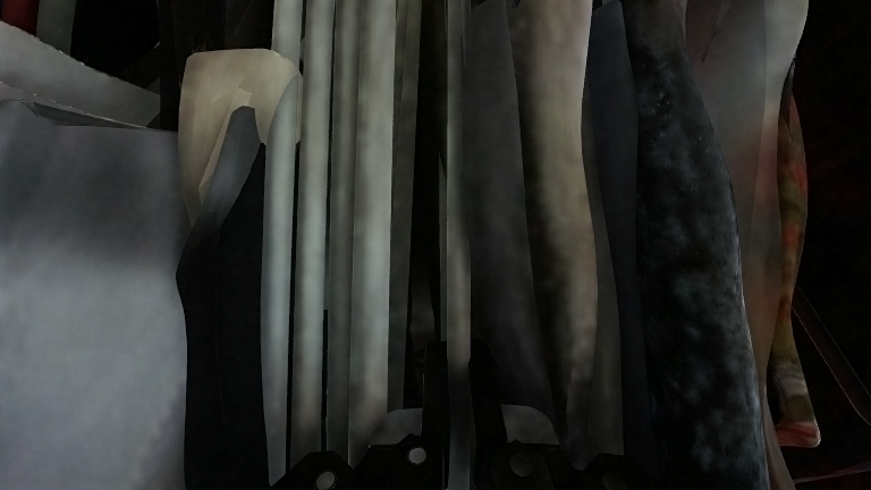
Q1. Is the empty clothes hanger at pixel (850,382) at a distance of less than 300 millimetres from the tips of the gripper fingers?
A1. Yep.

